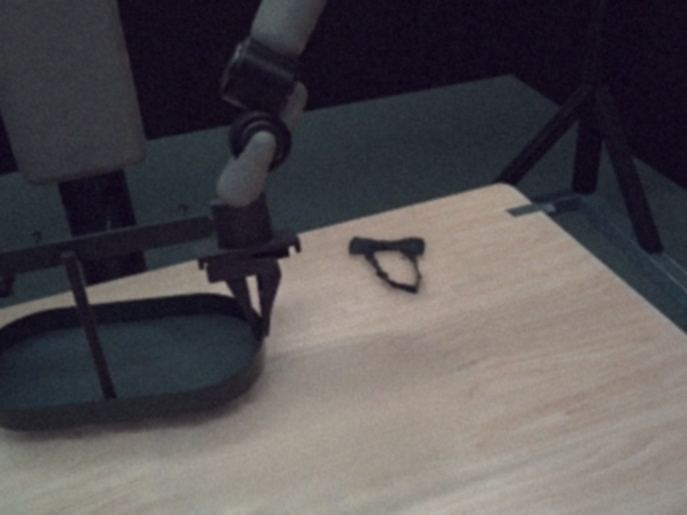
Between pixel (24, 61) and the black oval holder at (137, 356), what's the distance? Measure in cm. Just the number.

40.6

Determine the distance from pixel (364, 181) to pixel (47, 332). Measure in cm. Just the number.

167.4

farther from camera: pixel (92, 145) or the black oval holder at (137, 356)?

pixel (92, 145)

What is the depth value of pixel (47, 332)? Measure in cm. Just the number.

89.8

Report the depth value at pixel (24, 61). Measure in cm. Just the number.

99.4

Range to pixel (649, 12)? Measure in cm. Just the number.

235.1

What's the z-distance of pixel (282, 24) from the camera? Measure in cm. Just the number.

76.9

